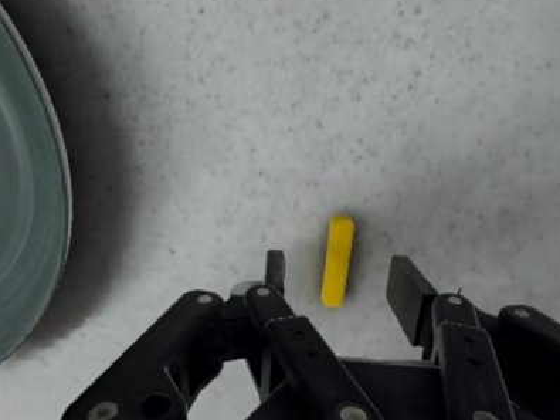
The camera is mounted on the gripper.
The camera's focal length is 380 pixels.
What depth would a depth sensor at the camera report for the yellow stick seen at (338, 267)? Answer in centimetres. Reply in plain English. In this image, the depth of the yellow stick seen at (338, 267) is roughly 20.2 centimeters.
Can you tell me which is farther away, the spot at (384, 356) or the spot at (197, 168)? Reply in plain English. Depth comparison of the spot at (384, 356) and the spot at (197, 168): the farther is the spot at (384, 356).
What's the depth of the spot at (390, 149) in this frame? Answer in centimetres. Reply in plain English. The spot at (390, 149) has a depth from the camera of 19.4 centimeters.
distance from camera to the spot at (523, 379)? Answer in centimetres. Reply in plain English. The image puts the spot at (523, 379) at a depth of 12.1 centimeters.
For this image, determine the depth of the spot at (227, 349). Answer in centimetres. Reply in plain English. The spot at (227, 349) has a depth from the camera of 11.6 centimeters.
